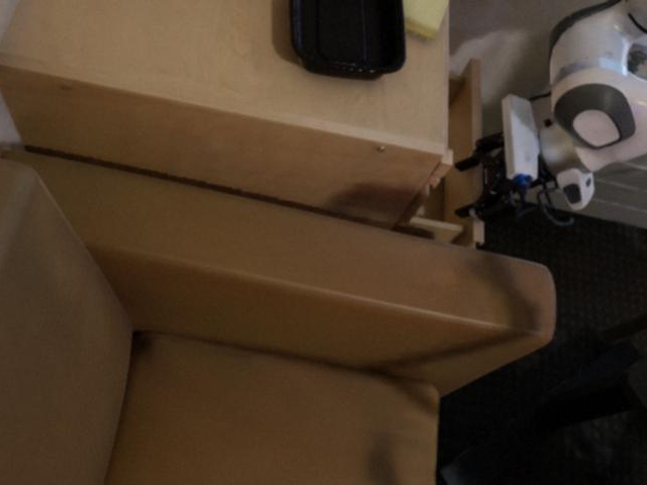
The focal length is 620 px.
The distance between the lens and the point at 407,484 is 903 mm.
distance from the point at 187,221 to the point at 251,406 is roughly 328 mm
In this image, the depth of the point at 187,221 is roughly 717 mm.
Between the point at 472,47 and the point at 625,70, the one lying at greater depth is the point at 472,47.
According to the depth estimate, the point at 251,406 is 903 mm from the camera.
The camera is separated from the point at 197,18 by 797 mm.
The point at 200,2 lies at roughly 809 mm from the camera.
